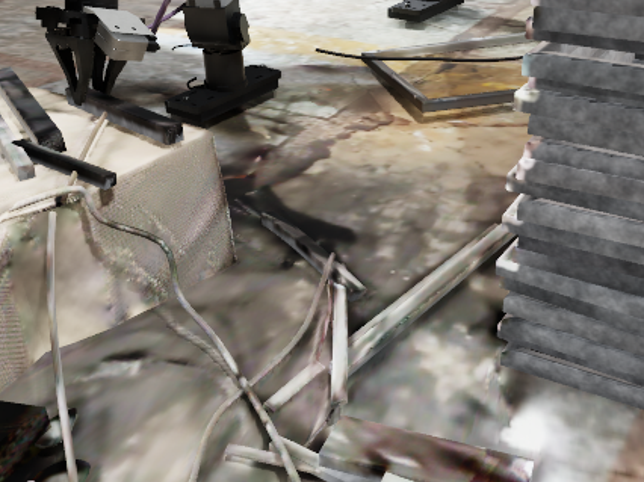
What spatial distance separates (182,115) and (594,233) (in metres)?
0.782

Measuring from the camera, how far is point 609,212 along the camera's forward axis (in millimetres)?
611

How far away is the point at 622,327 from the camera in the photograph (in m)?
0.658

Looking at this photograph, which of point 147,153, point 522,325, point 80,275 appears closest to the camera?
point 522,325

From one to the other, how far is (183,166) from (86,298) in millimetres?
167

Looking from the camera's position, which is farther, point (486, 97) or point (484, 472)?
point (486, 97)

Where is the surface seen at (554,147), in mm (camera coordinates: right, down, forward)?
(180, -72, 615)

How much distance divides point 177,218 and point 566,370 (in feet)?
1.360

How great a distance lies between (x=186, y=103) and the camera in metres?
1.220

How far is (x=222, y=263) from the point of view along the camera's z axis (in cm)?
88.5

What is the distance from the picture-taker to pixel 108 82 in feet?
2.984

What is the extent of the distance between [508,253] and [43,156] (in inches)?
18.05

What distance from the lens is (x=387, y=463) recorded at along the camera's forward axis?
59.6 centimetres

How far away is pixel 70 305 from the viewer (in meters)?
0.769

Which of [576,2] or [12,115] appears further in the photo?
[12,115]

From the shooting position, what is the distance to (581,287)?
2.157ft

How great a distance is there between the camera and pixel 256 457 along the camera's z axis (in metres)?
0.626

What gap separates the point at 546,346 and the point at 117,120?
1.667 feet

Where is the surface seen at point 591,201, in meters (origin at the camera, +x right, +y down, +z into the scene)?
(0.210, -0.030, 0.615)

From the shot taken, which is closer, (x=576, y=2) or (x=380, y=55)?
(x=576, y=2)

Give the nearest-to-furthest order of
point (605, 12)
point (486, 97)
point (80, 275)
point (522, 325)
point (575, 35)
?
point (605, 12) → point (575, 35) → point (522, 325) → point (80, 275) → point (486, 97)

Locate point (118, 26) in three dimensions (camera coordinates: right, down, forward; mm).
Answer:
(-210, -222, 834)

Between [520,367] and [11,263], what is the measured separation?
46.8cm
